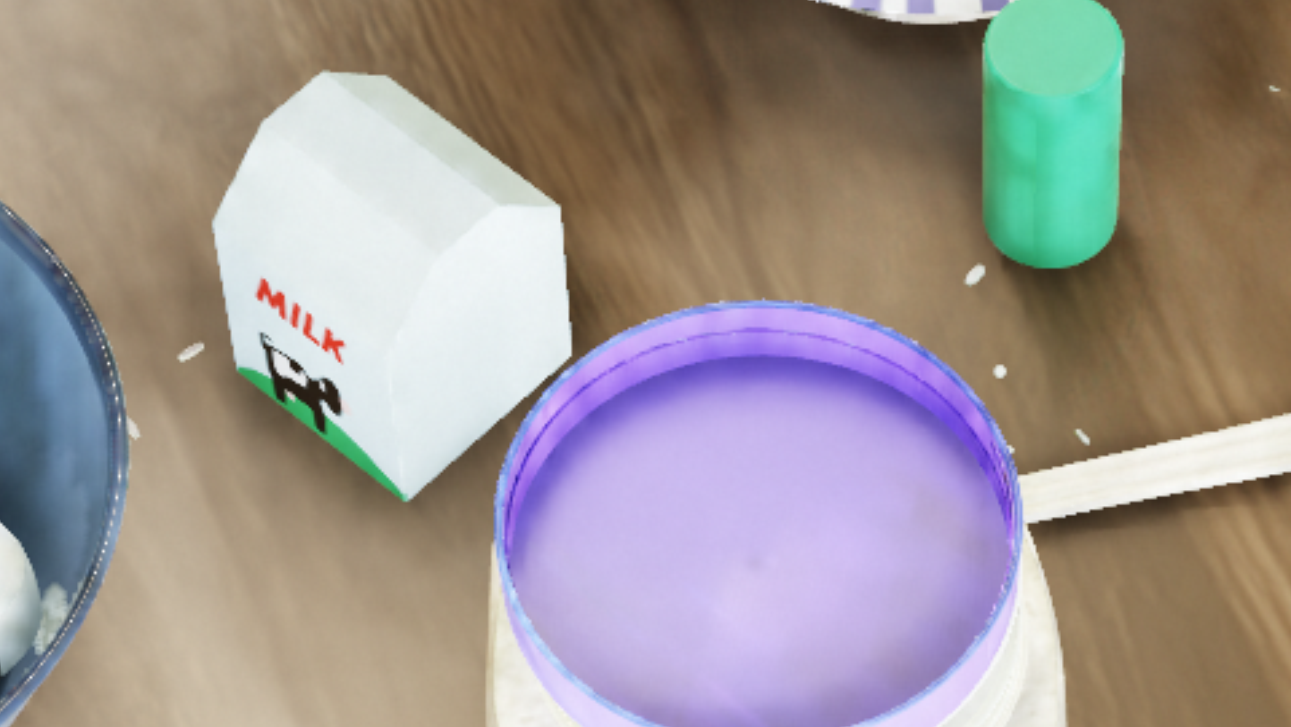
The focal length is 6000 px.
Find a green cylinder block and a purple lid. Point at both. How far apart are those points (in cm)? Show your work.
Green cylinder block: pixel (1072, 41), depth: about 124.0 cm
Purple lid: pixel (785, 446), depth: about 107.4 cm
Offset across the image: about 10.4 cm
Depth offset = 124.0 - 107.4 = 16.6 cm
Straight-line distance = sqrt(offset across the image^2 + depth offset^2) = sqrt(10.4^2 + 16.6^2) = 19.6 cm
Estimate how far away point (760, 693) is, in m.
1.046
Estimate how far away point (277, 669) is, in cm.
122.8
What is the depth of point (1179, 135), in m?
1.303
